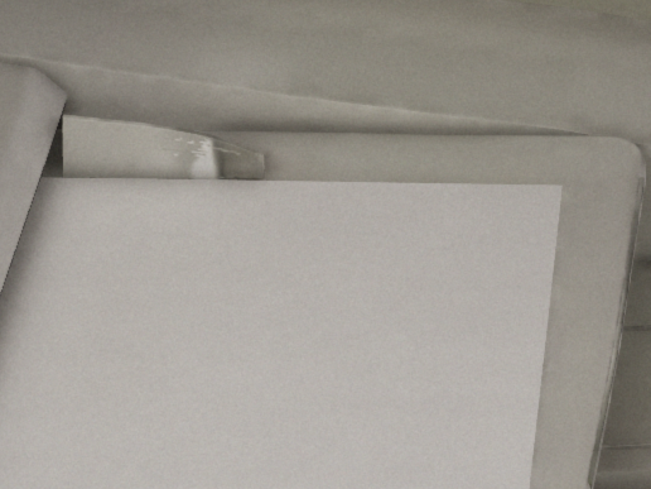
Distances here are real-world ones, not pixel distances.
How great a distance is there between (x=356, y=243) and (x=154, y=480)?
16.6cm

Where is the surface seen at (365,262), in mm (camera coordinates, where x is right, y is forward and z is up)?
(19, 1718, -8)

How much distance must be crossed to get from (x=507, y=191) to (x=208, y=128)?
161mm

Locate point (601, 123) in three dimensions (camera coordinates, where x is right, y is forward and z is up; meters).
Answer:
(0.133, 1.770, 0.058)

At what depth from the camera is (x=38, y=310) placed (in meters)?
1.73

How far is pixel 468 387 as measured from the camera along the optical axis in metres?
1.65

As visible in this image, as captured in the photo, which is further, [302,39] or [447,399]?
[302,39]

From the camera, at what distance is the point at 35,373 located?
169.6 centimetres

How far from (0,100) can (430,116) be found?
0.21m

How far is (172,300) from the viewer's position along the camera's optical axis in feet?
5.63

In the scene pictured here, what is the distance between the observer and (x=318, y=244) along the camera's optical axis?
173.1 cm

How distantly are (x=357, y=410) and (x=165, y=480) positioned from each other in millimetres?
92

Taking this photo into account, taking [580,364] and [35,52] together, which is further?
[35,52]

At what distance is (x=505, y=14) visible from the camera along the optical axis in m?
1.83

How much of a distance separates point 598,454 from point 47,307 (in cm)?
27.8

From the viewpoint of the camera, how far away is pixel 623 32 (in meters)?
1.83

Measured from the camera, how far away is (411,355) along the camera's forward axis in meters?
1.67

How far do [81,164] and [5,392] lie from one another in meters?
0.14

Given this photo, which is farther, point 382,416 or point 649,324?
point 649,324

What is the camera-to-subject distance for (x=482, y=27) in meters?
1.82

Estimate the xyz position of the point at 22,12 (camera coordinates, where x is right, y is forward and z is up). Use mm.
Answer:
(-150, 1818, 115)
